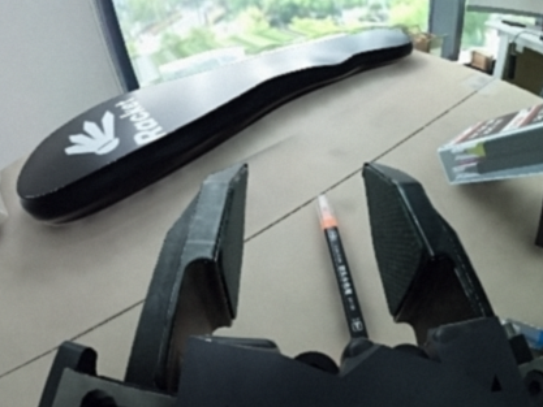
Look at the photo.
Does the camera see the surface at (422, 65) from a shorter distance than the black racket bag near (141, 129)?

no

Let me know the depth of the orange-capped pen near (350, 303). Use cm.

16.6 centimeters

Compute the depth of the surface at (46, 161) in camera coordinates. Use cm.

27.2 centimeters

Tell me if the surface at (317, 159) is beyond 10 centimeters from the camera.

yes

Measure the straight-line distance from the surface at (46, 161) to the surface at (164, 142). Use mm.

155 millimeters

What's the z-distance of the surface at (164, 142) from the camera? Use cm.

26.8 centimeters

